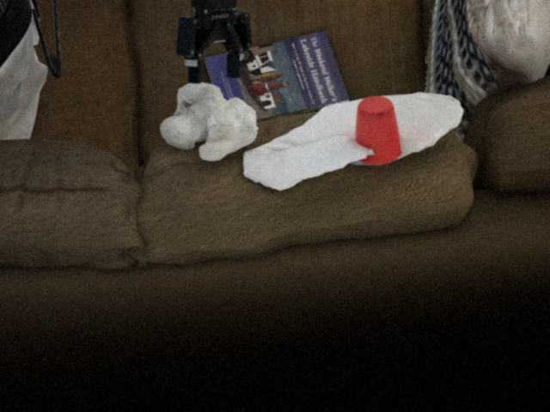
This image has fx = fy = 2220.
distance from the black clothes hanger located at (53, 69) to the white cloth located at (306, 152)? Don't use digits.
forty-eight centimetres
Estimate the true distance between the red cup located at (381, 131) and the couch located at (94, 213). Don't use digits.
forty-five centimetres
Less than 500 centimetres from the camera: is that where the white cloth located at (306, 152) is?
yep
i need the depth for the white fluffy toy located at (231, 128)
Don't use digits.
three hundred forty centimetres
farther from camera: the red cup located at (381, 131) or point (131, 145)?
point (131, 145)
